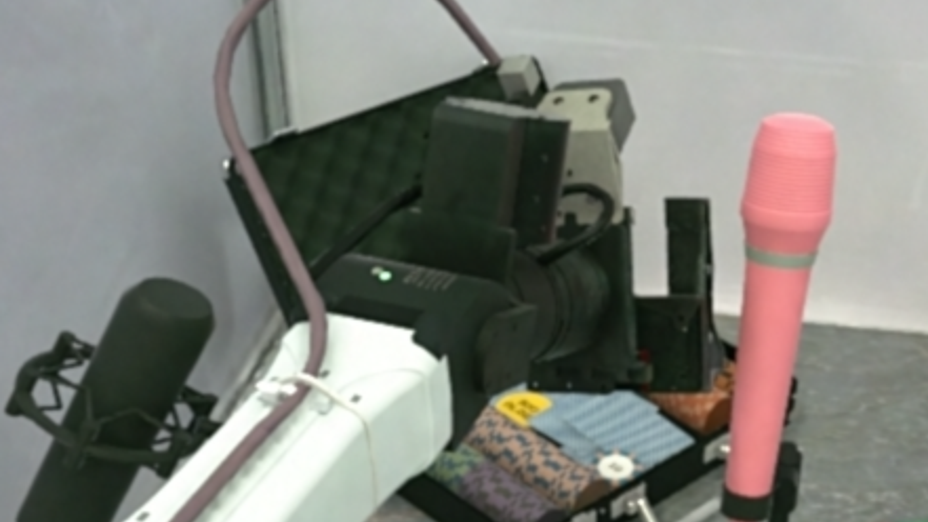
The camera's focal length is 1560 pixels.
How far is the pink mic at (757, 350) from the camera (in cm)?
84.3
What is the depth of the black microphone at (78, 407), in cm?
81.9
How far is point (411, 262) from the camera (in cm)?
68.1
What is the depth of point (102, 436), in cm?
82.2
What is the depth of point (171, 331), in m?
0.797
